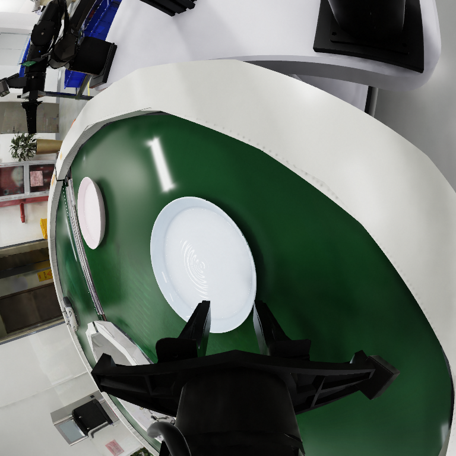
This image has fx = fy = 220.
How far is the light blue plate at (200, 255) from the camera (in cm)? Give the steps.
Actual size ≈ 17.9 cm
Edge pixels: (171, 201), (235, 328)
Size in pixels = sqrt((235 - 171)^2 + (328 - 201)^2) = 142 px
Depth = focal length * actual size / size in pixels = 220 * 17.9 / 142 = 27.7 cm
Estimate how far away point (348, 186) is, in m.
0.14
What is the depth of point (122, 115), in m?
0.31
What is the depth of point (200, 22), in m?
0.24
